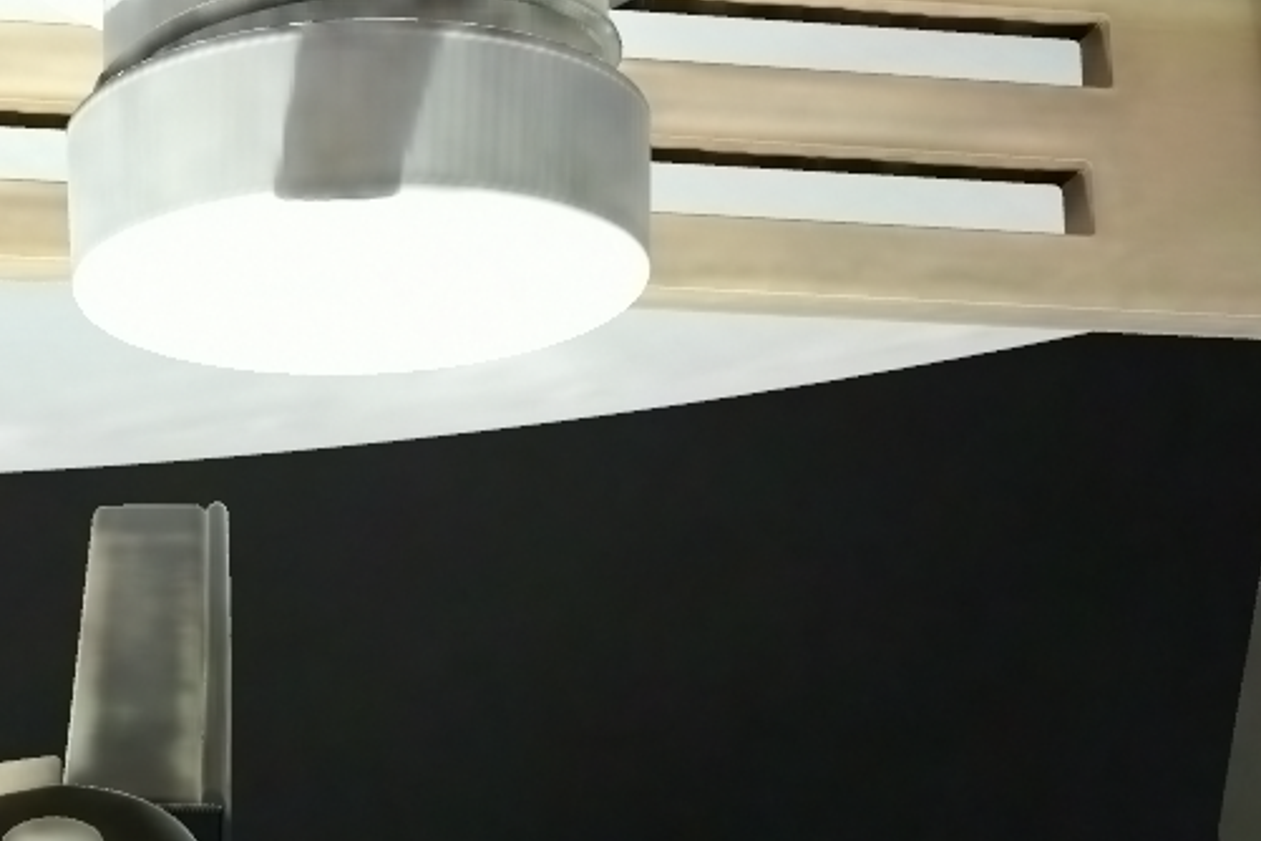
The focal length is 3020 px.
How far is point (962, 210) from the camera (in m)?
0.499
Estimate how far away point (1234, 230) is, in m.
0.388
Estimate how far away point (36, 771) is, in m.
0.142
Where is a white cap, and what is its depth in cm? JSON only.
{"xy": [190, 180], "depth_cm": 19.1}
